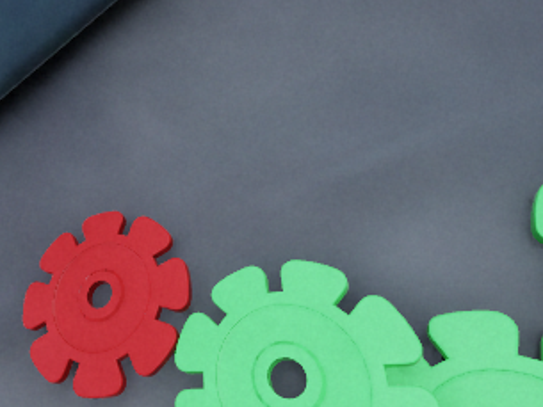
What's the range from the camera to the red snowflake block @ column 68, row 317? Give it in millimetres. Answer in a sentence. The depth is 69 mm.
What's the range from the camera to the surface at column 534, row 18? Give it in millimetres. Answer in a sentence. The depth is 86 mm.
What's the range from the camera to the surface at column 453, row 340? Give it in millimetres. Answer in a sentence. The depth is 63 mm.
